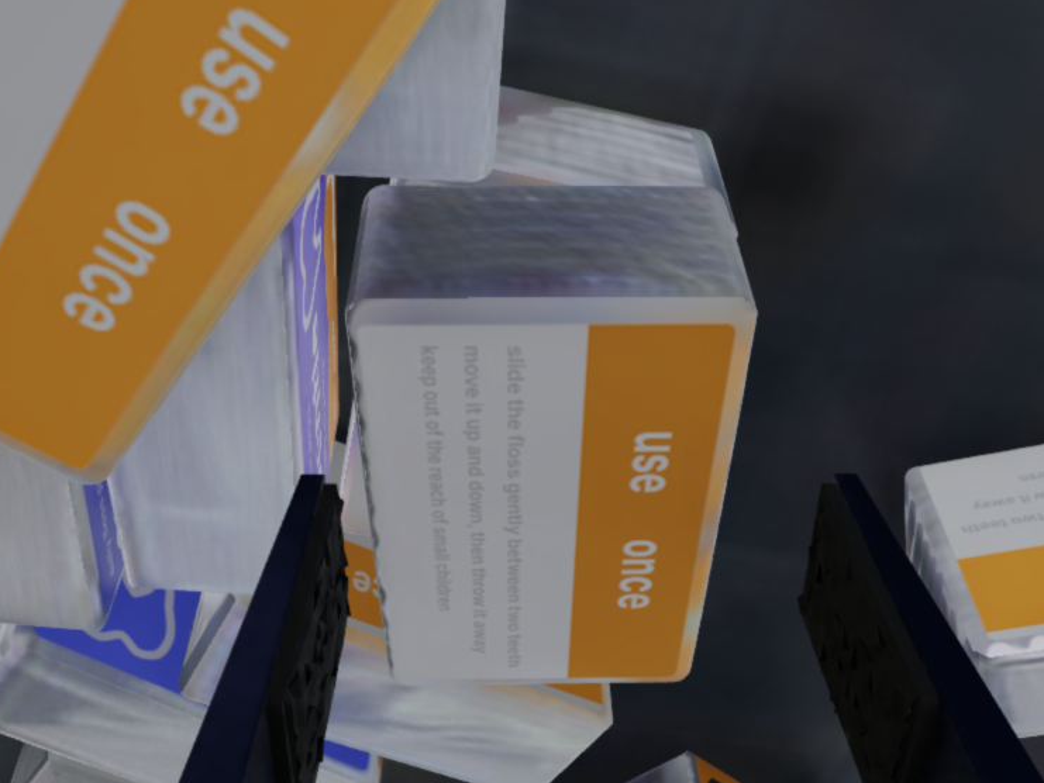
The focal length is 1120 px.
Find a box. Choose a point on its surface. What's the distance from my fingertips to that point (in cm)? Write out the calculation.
Where the fingertips would meet: pixel (576, 547), depth ≈ 18.1 cm
Box: pixel (512, 303), depth ≈ 15.2 cm
Ahead = object depth - fingertip depth = 15.2 - 18.1 = -2.9 cm
Right of the fingertips ≈ -1.1 cm
Down from the fingertips ≈ -3.5 cm
Total distance = sqrt(ahead^2 + right^2 + down^2) = sqrt((-2.9)^2 + (-1.1)^2 + (-3.5)^2) = 4.7 cm
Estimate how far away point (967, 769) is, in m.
0.124
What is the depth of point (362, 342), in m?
0.156
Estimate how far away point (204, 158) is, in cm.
11.0
